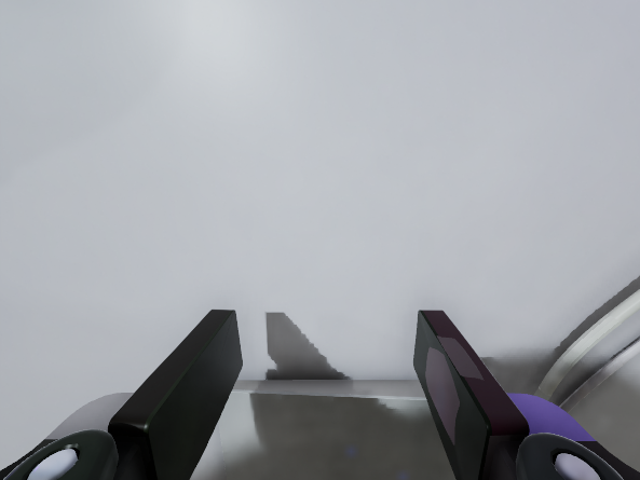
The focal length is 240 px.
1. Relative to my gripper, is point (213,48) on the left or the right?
Left, no doubt.
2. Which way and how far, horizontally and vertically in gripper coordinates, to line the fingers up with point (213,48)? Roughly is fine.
You'd move 4 centimetres left and 9 centimetres up.
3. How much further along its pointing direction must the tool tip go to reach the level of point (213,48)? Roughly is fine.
Close to 2 centimetres.
